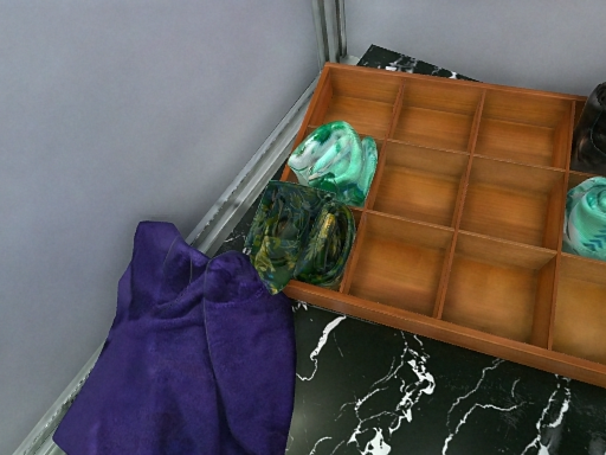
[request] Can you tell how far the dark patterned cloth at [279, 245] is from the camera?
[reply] 368 millimeters
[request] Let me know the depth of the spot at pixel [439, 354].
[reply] 379 millimeters
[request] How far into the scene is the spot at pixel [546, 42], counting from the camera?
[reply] 416 millimeters
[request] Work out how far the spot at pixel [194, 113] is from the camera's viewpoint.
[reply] 426 millimeters
